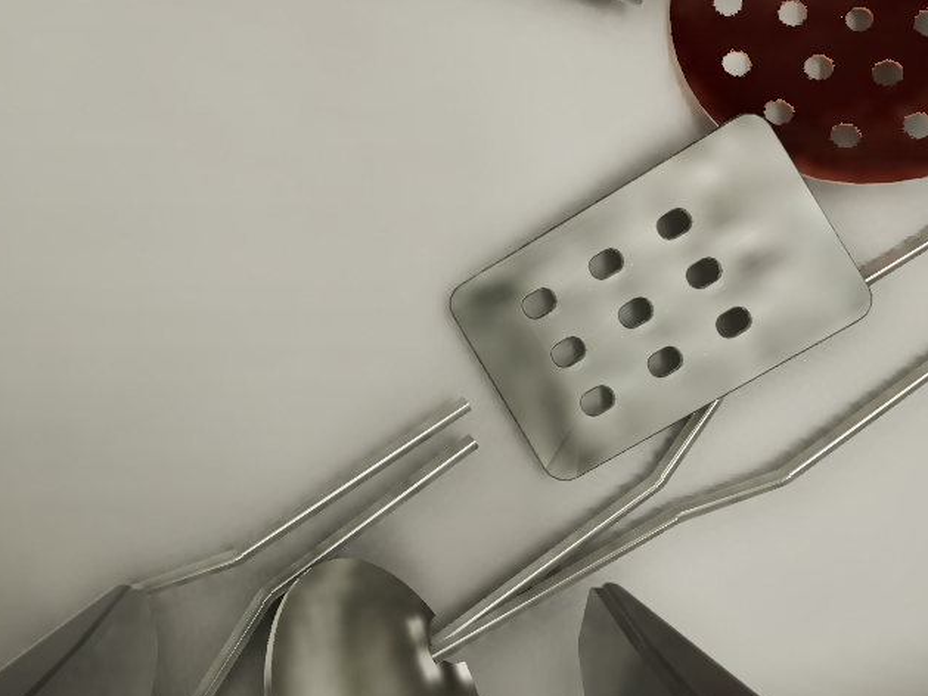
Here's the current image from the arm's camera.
From the end effector fingertips to the slotted metal spatula at (736, 183) it is 6.7 centimetres.
Measured at the fingertips, my distance to pixel (874, 593) is 7.1 centimetres.
Distance from the fingertips to pixel (418, 286): 4.3 centimetres.
